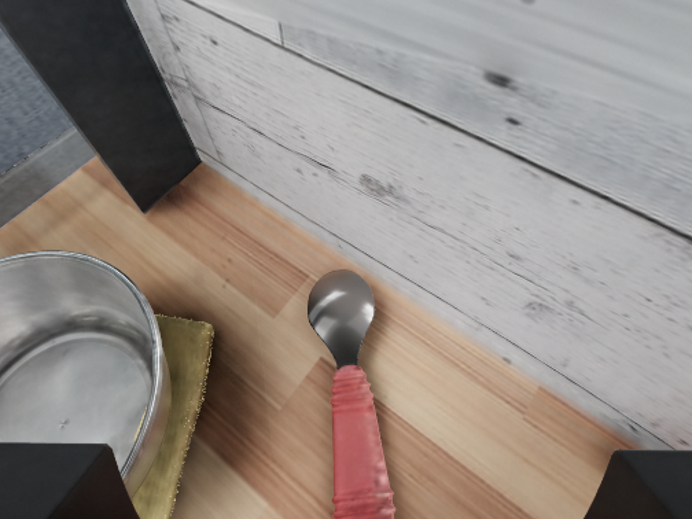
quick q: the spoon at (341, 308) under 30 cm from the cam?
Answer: Yes.
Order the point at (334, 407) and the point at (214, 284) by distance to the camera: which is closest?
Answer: point at (334, 407)
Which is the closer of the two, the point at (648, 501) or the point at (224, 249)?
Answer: point at (648, 501)
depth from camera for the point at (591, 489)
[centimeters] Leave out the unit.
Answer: 18.5
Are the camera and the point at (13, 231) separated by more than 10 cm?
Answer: Yes.
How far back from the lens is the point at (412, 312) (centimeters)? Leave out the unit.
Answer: 22.3
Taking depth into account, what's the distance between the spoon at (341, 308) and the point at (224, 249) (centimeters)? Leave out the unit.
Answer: 8.0
